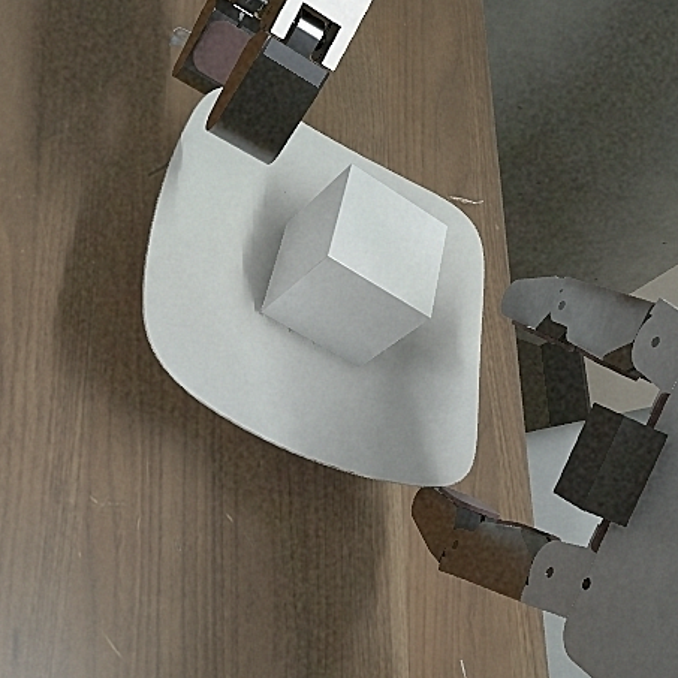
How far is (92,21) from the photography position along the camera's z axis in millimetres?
696

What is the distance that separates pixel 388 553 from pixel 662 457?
0.836 ft

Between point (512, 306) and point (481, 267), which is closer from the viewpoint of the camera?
point (512, 306)

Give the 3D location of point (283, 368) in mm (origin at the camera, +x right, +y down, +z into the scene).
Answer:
(-29, 16, 584)

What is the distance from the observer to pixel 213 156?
0.610 metres

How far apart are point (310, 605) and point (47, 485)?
0.518 ft

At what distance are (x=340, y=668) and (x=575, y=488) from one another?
22.7 cm

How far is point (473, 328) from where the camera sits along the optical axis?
26.13 inches

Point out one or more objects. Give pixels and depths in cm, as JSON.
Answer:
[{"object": "white cube", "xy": [391, 259], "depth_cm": 56.7}]

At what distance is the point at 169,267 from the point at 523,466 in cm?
30.1

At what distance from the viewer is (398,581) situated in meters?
0.641

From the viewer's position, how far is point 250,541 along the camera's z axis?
23.59 inches

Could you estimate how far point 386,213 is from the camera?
1.904ft

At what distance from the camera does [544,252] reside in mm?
1866

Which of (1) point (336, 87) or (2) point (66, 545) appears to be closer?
(2) point (66, 545)

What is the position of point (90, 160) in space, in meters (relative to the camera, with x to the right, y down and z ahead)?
(-0.144, -0.103, 0.650)

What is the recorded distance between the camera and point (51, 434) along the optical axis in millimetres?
563

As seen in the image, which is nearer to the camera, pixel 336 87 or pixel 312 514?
pixel 312 514
